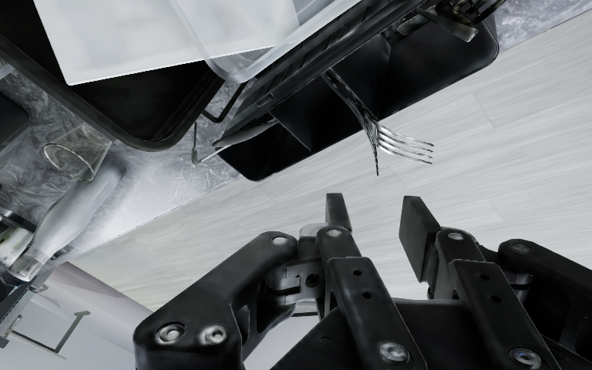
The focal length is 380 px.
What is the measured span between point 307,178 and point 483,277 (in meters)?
1.884

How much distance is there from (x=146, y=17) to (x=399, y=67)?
200 mm

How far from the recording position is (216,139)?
24.29 inches

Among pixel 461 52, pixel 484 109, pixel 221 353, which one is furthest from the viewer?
pixel 484 109

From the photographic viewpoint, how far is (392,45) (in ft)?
1.168

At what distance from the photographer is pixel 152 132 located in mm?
316

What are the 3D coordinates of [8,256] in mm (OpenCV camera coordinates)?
(-858, 213, 1133)

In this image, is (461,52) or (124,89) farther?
(124,89)

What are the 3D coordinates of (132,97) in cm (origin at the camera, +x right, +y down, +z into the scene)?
(-13.5, -7.2, 31.3)

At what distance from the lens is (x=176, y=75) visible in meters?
0.347

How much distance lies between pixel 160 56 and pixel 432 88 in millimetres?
190

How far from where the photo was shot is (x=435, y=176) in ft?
5.567

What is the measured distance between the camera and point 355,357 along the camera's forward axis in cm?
7.7

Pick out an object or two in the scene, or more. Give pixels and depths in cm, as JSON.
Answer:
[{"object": "metal utensil", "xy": [461, 30], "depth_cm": 20.7}, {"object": "drinking glass", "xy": [83, 147], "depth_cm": 64.1}, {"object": "black dish rack", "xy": [266, 97], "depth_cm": 30.3}, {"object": "fork", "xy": [364, 118], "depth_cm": 28.2}]

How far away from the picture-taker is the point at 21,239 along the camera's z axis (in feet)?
3.836

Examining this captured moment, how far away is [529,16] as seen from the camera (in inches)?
13.81

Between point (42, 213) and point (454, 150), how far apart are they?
1.482 meters

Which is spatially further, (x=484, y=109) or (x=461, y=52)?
(x=484, y=109)
